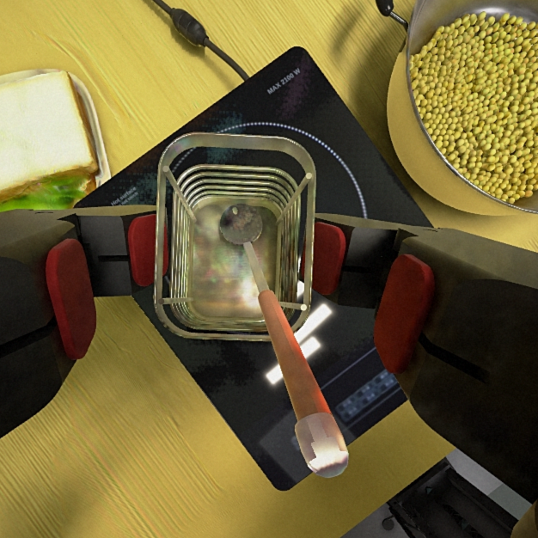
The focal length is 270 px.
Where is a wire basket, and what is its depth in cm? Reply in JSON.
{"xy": [230, 296], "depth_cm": 21.8}
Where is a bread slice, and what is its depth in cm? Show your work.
Location: (45, 117)
Endpoints: (12, 80), (41, 182)
Span in pixels = √((41 − 12)² + (182 − 80)²) = 106 px
Physical span ≈ 10.9 cm
Depth = focal length × physical span ÷ span in pixels = 270 × 10.9 ÷ 106 = 27.8 cm
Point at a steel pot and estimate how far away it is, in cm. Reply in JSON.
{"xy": [406, 133], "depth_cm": 26.1}
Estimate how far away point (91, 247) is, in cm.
11.8
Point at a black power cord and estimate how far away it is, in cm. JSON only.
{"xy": [186, 23], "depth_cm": 27.8}
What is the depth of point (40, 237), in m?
0.07
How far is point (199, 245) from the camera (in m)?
0.22
